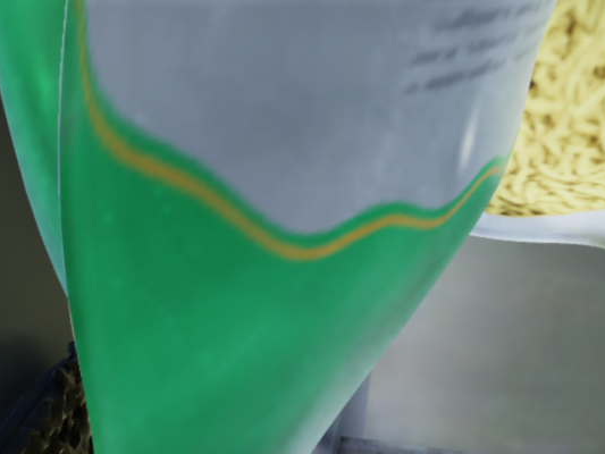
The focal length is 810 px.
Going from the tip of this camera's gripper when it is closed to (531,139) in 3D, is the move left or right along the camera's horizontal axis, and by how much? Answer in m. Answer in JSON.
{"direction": "right", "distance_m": 0.070}

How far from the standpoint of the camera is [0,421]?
0.107 m

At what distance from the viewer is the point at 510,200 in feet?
1.020

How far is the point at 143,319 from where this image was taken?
8.0 cm

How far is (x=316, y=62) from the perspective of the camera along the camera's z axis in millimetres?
72

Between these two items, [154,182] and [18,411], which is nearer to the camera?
[154,182]

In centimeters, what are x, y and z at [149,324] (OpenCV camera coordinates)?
(-1.5, 1.0, 8.1)

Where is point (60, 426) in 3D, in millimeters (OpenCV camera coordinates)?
(-33, 27, 112)

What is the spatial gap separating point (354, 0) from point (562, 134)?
235 mm

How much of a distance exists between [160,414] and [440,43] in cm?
4.8

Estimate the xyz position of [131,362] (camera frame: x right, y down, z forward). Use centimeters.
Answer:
(-1.7, 1.3, 8.1)

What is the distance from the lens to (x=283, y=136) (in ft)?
0.249

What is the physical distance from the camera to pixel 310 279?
91mm

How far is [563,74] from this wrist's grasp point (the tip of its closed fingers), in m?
0.185

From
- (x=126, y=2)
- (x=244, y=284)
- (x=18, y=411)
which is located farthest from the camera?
(x=18, y=411)

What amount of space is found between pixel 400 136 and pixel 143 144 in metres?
0.029

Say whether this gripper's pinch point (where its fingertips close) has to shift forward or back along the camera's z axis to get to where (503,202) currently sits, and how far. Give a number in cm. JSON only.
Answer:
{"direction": "forward", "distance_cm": 18.2}

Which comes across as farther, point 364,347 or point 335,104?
point 364,347

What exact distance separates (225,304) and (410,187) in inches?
0.99

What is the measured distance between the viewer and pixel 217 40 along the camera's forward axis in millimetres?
67

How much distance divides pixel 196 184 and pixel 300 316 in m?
0.025

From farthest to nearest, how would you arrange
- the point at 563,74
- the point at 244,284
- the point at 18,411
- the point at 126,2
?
the point at 563,74
the point at 18,411
the point at 244,284
the point at 126,2

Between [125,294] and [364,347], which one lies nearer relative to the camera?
[125,294]

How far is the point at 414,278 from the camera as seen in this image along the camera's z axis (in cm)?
11.1

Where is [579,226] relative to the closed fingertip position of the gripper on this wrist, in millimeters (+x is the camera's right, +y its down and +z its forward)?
(99, -24, 195)

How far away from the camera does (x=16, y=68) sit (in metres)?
0.071

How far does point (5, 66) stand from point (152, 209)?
0.060 feet
